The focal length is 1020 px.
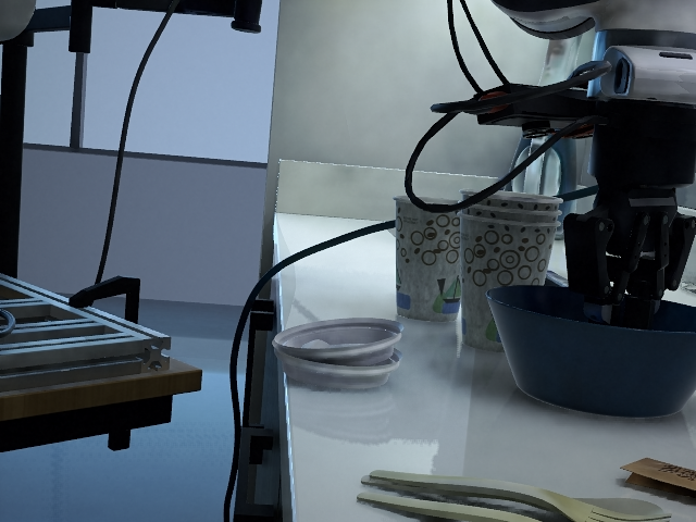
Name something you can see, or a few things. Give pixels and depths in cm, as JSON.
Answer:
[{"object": "cream disposable spoon", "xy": [468, 513], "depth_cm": 46.6}, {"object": "dark blue power cable", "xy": [333, 241], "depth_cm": 112.8}, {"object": "cream plastic fork", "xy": [546, 499], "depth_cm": 47.6}, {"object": "paper cup", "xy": [544, 203], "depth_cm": 84.3}]

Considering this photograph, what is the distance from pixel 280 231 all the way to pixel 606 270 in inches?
39.32

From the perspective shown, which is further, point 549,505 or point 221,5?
point 221,5

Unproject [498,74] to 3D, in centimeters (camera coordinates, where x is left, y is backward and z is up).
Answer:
(-13.1, -88.4, 16.2)

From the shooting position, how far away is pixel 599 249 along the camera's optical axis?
2.284 ft

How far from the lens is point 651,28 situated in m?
0.682

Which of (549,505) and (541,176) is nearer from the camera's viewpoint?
(549,505)

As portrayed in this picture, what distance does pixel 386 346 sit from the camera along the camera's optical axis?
27.55 inches

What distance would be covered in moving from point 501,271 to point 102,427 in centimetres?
48.9

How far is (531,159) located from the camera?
2.214ft

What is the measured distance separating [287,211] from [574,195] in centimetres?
105.8

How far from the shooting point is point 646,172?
70.1 cm

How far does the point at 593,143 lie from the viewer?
2.405 ft

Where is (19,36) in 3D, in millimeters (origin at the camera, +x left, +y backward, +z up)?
(436, -1352, 298)

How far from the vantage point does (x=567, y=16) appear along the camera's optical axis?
2.430 feet

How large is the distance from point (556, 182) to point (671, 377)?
1237 millimetres

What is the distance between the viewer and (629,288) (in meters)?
0.773

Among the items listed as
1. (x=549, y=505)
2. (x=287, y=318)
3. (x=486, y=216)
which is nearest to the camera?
(x=549, y=505)
